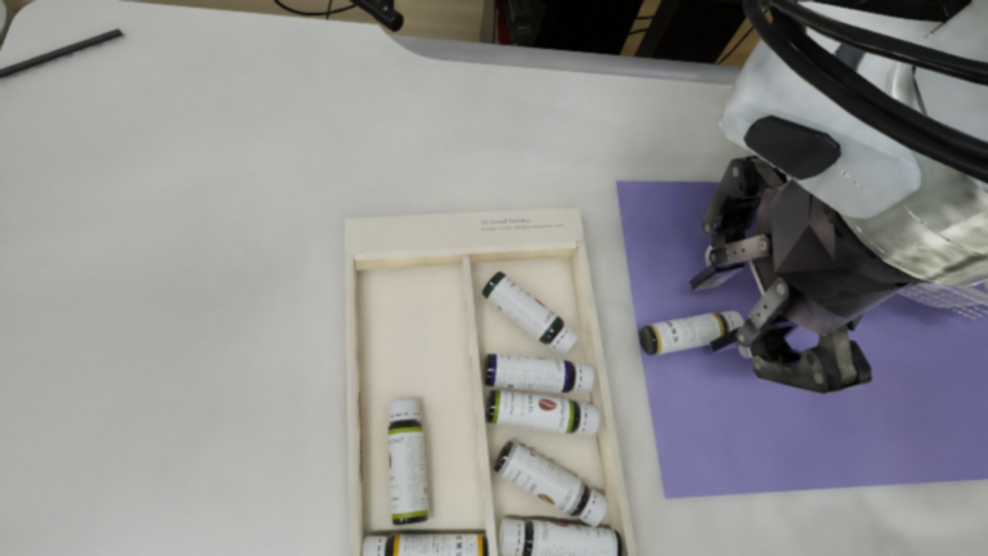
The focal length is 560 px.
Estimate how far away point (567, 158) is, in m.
0.50
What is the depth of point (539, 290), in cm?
44.8
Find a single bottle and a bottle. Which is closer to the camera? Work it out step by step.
Single bottle: at (651, 335), depth ≈ 42.0 cm
Bottle: at (402, 458), depth ≈ 36.7 cm
Compare the depths: 36.7 < 42.0
Closer: bottle
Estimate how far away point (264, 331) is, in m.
0.41
